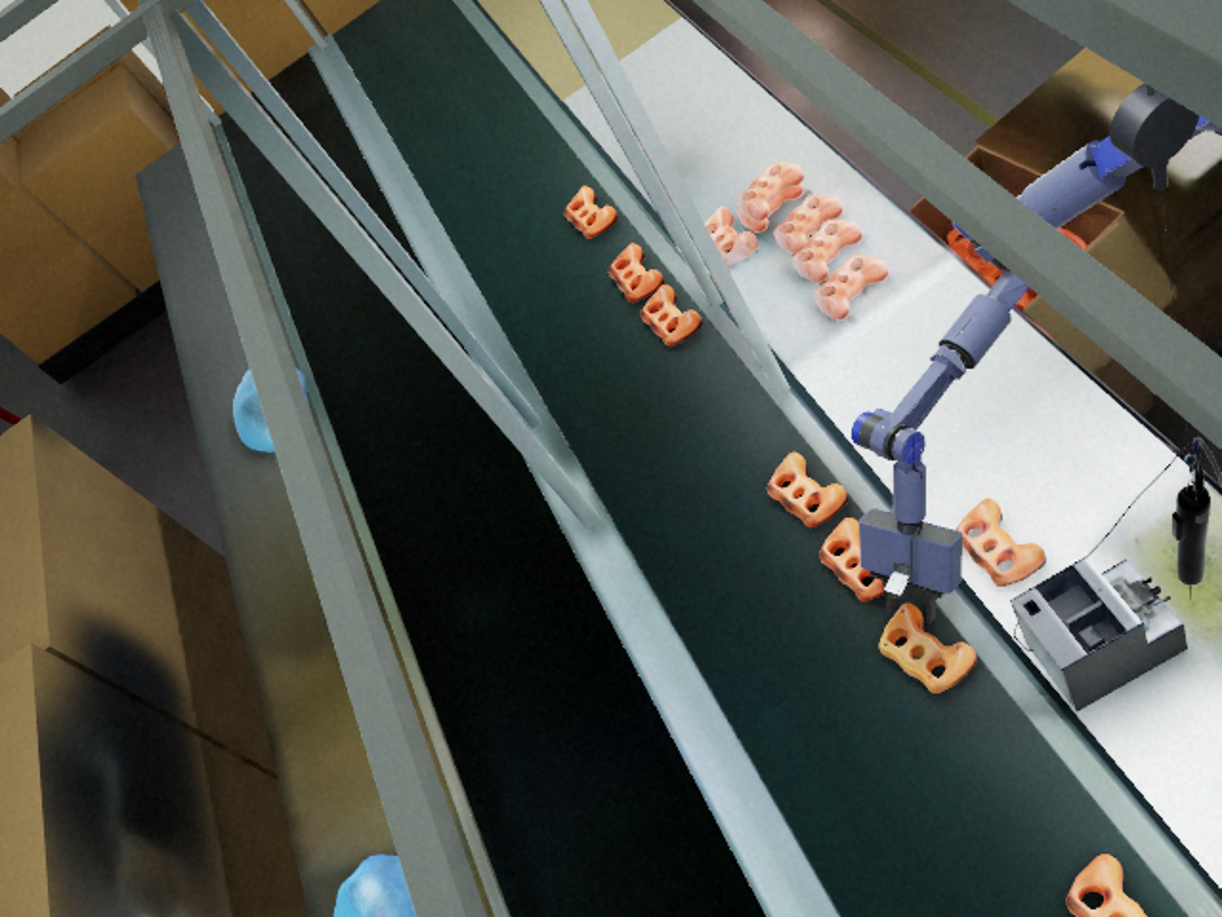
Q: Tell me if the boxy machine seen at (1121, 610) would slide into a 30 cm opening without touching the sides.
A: yes
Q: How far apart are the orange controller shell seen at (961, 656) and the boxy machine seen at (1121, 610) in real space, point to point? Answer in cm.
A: 25
